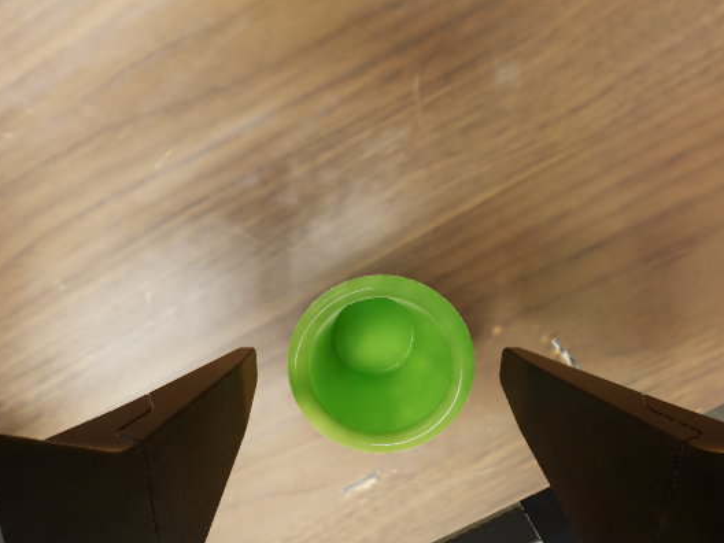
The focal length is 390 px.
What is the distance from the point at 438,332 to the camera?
114 mm

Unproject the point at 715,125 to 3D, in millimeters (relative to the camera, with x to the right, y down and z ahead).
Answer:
(112, -47, 131)

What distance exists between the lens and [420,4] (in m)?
0.120

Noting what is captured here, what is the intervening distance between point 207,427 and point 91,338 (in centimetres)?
8.8

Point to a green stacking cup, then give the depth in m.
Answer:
(380, 370), 0.137 m

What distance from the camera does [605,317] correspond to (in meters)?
0.140

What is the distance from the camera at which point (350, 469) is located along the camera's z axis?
5.75 inches

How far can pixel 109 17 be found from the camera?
0.380 ft

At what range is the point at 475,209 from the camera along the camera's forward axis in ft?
0.432

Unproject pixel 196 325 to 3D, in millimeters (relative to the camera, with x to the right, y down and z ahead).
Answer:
(-58, 19, 134)

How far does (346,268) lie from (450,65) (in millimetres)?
72

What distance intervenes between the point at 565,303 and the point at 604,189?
3.9 centimetres

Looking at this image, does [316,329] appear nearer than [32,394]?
Yes

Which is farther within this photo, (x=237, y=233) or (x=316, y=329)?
(x=237, y=233)

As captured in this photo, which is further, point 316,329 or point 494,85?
point 494,85

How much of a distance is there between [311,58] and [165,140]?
2.11 inches

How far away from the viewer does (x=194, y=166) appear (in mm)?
125

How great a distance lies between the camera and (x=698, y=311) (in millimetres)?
142
